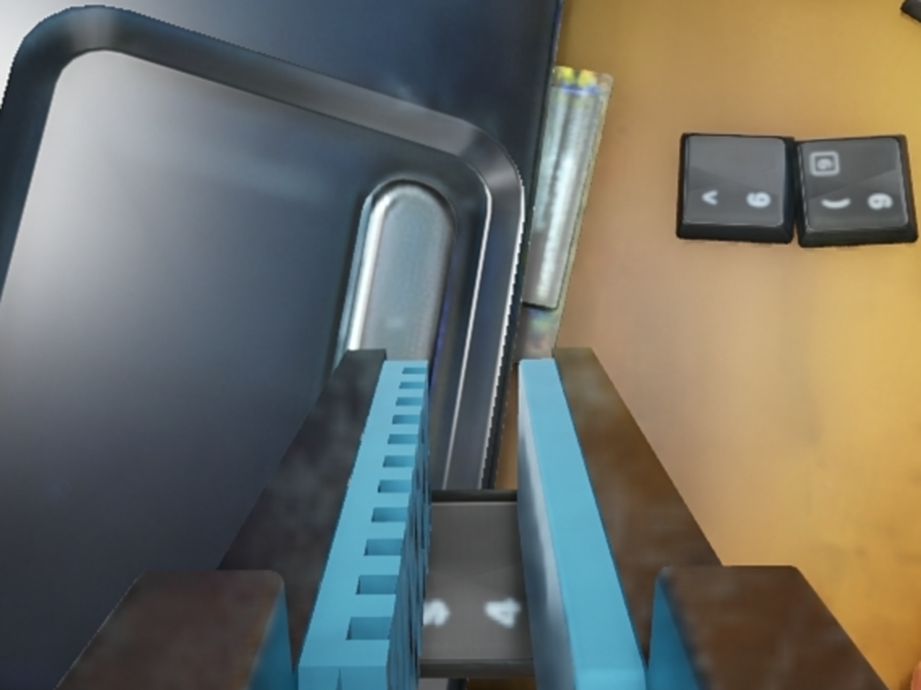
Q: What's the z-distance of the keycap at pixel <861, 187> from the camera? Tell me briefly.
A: It's roughly 14.4 cm from the lens.
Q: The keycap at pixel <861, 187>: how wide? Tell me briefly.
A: Looks like 1.8 cm.
